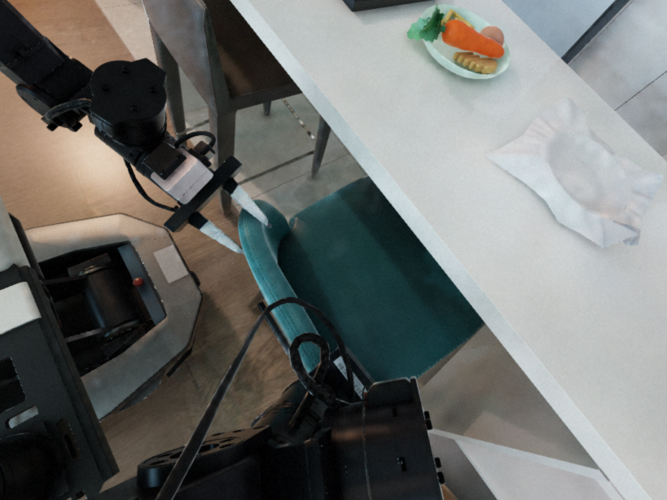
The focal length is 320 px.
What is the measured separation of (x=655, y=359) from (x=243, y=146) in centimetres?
144.2

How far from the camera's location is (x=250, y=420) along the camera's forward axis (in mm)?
1063

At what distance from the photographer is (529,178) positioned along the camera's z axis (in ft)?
1.673

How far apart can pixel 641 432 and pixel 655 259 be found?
29.6 centimetres

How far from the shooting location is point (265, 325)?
117.6 cm

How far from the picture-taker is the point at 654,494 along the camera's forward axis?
0.372 m

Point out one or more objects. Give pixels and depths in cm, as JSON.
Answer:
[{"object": "orange carrot", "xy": [462, 40], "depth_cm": 55.0}, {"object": "white crumpled sheet", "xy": [553, 143], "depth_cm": 54.6}]

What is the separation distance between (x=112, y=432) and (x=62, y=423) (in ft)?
2.331

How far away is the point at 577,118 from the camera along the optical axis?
22.54 inches

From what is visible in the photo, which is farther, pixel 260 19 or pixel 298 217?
pixel 298 217

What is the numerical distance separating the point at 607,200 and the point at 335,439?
0.624m

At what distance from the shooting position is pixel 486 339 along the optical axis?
1.093 meters

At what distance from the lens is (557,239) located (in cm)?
48.9

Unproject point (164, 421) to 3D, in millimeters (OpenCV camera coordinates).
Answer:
(-504, 514, 1019)

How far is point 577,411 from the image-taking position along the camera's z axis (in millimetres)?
394

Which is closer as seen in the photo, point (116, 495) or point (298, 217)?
point (116, 495)

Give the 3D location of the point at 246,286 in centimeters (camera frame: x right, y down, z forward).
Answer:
(-31.5, 13.1, 121.2)

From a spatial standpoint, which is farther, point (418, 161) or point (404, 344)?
point (404, 344)
